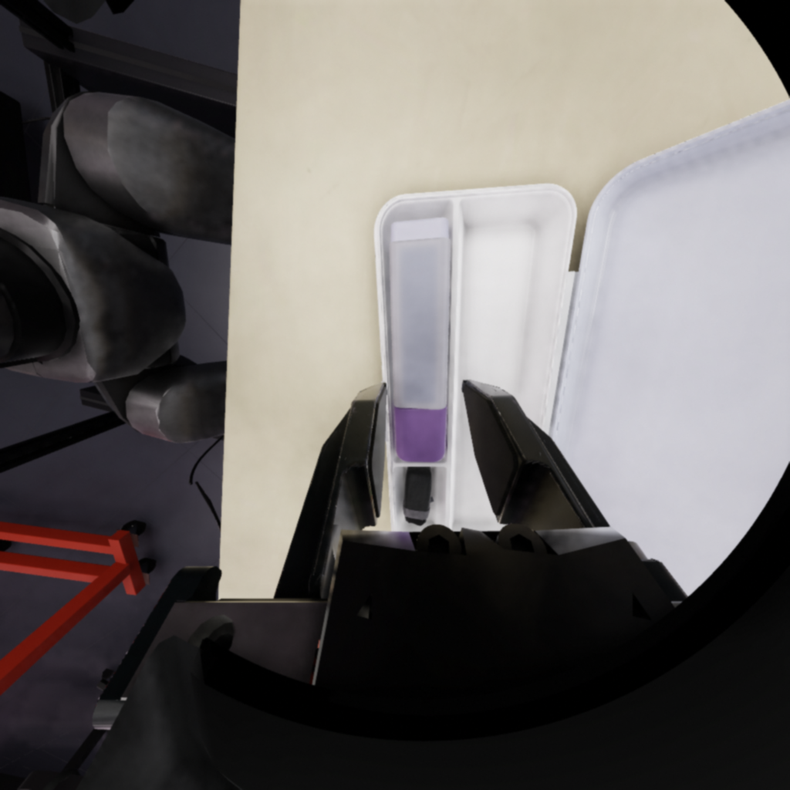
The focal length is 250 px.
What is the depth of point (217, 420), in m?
0.32
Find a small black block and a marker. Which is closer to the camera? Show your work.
Small black block: at (412, 505), depth ~ 15.8 cm
Marker: at (410, 345), depth ~ 11.9 cm
Depths: 11.9 < 15.8
Closer: marker
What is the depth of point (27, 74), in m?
0.73
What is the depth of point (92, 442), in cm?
112.3
